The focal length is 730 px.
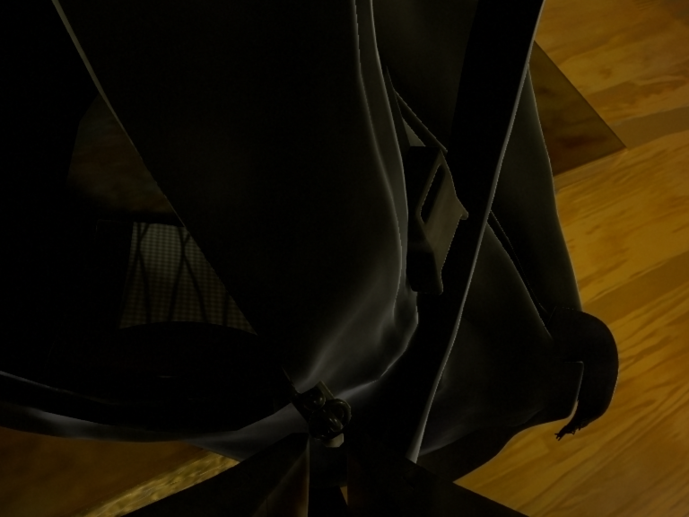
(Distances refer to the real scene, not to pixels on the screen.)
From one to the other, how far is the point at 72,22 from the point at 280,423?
0.505 ft

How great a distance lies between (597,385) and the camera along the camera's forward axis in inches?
13.49

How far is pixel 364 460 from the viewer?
13.8cm

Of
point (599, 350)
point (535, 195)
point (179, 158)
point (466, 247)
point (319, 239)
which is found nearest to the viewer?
point (179, 158)

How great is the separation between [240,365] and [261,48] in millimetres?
161

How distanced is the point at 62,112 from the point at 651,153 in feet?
5.033

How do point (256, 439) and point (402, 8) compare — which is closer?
point (256, 439)

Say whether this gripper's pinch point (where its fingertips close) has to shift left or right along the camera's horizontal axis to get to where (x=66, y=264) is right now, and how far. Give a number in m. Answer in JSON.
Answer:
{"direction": "left", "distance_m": 0.122}

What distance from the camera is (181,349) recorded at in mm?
230

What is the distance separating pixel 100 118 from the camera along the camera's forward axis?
372mm

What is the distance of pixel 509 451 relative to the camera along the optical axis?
1168 mm

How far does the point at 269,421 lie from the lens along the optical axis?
19.9cm

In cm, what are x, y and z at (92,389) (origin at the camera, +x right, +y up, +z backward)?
(-7.7, -4.0, -22.1)

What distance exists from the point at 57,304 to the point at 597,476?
3.509 feet

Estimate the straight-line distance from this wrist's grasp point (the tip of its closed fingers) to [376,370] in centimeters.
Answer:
2.7

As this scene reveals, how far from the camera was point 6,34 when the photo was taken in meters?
0.291

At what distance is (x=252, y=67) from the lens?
0.081 m

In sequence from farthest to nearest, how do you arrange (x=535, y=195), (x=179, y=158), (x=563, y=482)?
1. (x=563, y=482)
2. (x=535, y=195)
3. (x=179, y=158)

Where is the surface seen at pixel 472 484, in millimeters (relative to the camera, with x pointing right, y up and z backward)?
(197, -349, -1124)

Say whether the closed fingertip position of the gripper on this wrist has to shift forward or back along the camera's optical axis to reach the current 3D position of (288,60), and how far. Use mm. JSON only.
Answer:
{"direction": "back", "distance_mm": 86}

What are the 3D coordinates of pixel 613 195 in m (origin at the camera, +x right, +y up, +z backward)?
(0.564, 0.133, -1.532)

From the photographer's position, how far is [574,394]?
0.335m

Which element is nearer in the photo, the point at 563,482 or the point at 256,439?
the point at 256,439

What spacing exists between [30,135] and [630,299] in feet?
4.216

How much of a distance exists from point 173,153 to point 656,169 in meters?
1.689

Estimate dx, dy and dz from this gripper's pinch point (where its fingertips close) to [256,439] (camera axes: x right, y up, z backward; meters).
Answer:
(-0.025, -0.012, -0.056)

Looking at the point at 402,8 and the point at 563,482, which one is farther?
the point at 563,482
